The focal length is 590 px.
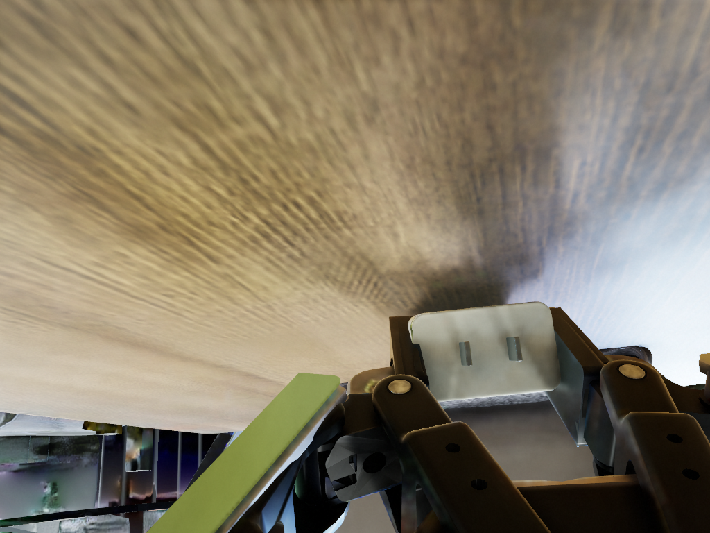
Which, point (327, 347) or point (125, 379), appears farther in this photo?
point (125, 379)

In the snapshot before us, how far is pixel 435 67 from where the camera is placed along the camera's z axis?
80 mm

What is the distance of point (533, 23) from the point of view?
73mm

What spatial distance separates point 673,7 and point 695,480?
0.067 meters

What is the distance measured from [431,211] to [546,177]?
0.024 metres

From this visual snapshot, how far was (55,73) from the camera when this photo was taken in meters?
0.076

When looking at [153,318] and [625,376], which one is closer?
[625,376]

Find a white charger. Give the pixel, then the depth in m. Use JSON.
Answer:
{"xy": [507, 357], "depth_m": 0.151}

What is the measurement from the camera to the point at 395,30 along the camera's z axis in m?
0.073

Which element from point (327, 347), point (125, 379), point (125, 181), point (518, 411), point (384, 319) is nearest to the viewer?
point (125, 181)

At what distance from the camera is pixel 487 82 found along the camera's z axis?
84 mm

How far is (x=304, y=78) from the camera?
0.080 meters

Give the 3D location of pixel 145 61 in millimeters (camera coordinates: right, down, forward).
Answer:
(-27, -26, 75)

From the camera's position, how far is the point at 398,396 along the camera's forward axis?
0.406 ft

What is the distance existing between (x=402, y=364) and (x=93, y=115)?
0.088 metres

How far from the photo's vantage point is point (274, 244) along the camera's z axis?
0.134m

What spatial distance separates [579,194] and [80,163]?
9.4cm

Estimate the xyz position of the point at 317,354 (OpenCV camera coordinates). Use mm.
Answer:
(-16, 37, 249)
